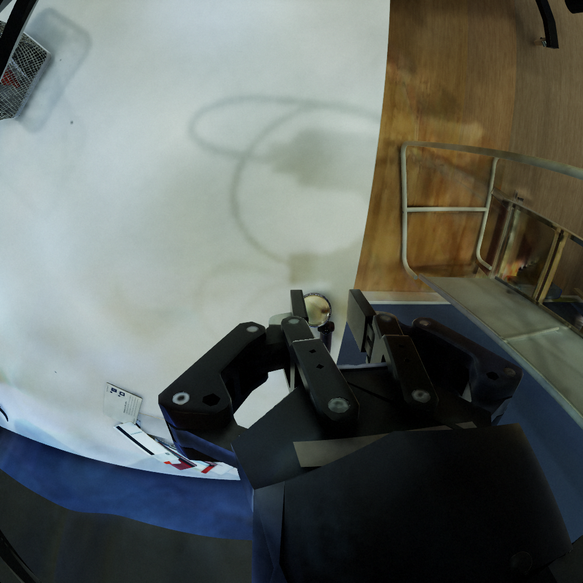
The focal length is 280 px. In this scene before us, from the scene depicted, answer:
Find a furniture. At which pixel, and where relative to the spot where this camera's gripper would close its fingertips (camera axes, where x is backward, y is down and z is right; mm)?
[550,335], offset (-414, 122, 751)

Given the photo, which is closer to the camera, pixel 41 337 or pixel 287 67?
pixel 287 67

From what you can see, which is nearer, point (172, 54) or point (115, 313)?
point (172, 54)

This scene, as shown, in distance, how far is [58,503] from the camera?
1.021ft

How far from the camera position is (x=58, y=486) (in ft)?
1.121

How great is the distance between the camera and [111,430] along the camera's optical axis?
1.168ft

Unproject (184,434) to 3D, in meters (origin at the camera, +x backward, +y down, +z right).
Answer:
(-0.076, 0.045, -0.033)

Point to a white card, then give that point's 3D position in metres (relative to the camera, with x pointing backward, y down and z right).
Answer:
[126,427], at (-0.343, 0.206, -0.249)

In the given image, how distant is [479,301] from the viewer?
776 millimetres

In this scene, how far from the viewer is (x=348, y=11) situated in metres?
0.136

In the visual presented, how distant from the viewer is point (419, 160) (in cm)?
87.3

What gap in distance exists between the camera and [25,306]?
0.770ft

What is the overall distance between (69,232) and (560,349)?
1.021 meters

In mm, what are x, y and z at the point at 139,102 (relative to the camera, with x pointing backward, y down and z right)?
(-160, -143, -116)

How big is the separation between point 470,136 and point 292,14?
1.047 metres

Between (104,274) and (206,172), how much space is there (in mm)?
138

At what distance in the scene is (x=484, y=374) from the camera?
0.277ft

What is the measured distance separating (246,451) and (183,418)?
0.073 feet

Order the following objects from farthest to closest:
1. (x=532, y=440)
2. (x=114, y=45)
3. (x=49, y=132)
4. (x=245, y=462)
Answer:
(x=532, y=440)
(x=49, y=132)
(x=114, y=45)
(x=245, y=462)
